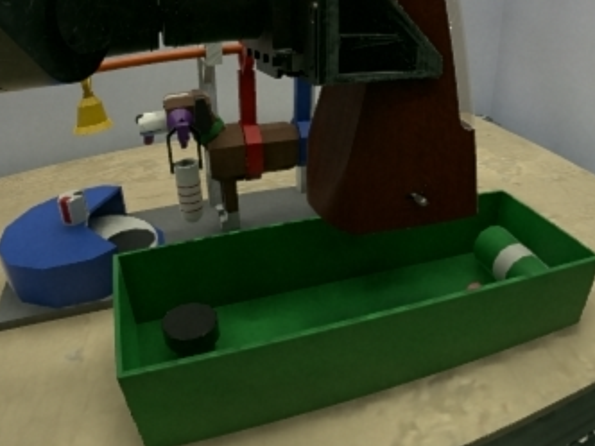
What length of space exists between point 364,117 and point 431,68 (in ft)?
0.162

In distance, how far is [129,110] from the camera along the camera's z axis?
0.788 meters

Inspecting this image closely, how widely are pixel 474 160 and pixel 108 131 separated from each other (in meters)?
0.665

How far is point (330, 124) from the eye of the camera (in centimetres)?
31.8

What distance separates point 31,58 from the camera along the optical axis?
0.151 metres

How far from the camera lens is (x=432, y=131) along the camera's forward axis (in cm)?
29.4

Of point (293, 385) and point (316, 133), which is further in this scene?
point (316, 133)

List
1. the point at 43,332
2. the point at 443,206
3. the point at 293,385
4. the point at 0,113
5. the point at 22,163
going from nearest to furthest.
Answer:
the point at 293,385 < the point at 443,206 < the point at 43,332 < the point at 0,113 < the point at 22,163

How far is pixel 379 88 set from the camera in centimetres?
27.5

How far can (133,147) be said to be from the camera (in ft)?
2.687

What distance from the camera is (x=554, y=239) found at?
0.387 metres

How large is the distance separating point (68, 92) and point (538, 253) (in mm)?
732

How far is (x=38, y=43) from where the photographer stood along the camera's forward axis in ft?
0.503

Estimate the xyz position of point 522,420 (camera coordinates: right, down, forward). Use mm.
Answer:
(154, 133, 287)

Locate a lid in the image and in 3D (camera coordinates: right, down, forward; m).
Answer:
[201, 335], at (-0.068, 0.078, 0.328)

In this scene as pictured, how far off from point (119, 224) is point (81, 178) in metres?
0.243

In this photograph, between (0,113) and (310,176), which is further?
(0,113)

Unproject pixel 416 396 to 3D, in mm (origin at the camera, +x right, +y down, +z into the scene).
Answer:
(82, 119, 311)
